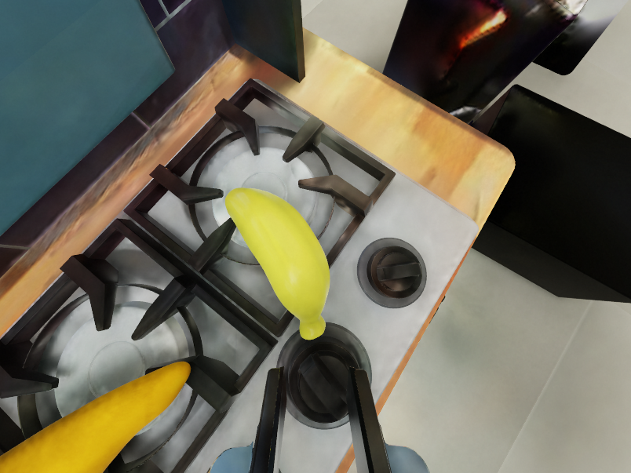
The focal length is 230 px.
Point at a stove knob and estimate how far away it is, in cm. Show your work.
Pixel: (399, 268)
Edge pixels: (394, 246), (394, 298)
Size in pixels = 298 - 246 = 52 px
Real size ≈ 3.4 cm
Depth = focal length × real size / size in pixels = 230 × 3.4 / 52 = 15.0 cm
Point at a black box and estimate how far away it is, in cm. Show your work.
Pixel: (578, 179)
Edge pixels: (527, 279), (600, 124)
Size in pixels = √((600 - 527)² + (279 - 124)²) = 171 px
Real size ≈ 46.4 cm
Depth = focal length × real size / size in pixels = 230 × 46.4 / 171 = 62.4 cm
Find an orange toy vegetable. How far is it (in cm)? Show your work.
Pixel: (81, 442)
Edge pixels: (75, 410), (107, 467)
Size in pixels = √((107 - 75)² + (467 - 410)²) = 65 px
Real size ≈ 3.0 cm
Depth = focal length × real size / size in pixels = 230 × 3.0 / 65 = 10.6 cm
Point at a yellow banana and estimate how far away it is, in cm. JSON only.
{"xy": [303, 269], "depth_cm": 10.9}
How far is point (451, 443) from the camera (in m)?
0.636
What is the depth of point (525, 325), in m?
0.701
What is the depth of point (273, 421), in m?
0.079
